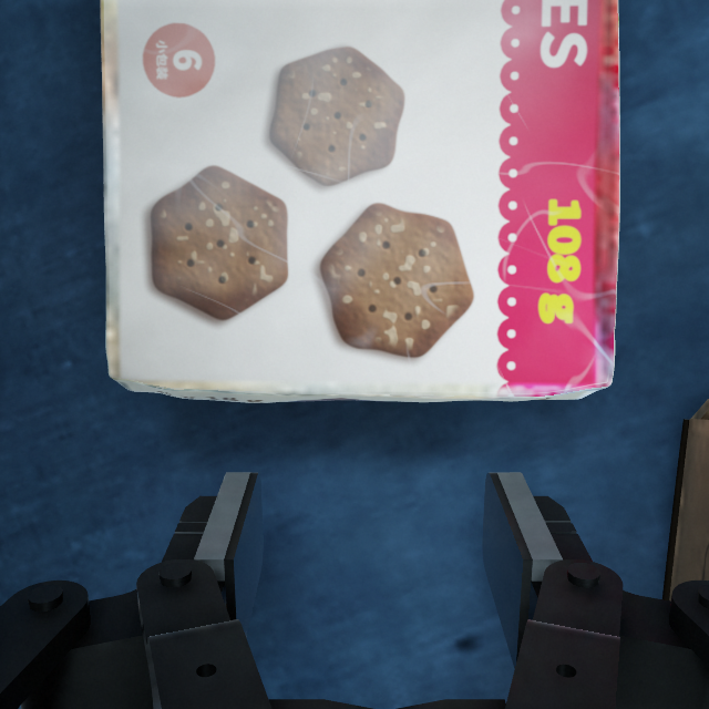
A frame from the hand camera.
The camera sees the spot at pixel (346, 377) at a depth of 6.5 inches.
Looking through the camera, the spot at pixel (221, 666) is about 4.1 inches away.
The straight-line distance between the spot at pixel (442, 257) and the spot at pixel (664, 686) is 3.3 inches.
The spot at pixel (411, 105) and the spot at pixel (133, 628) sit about 4.2 inches from each other.
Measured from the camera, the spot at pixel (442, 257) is 6.5 inches away.
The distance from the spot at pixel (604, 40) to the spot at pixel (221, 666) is 5.2 inches.
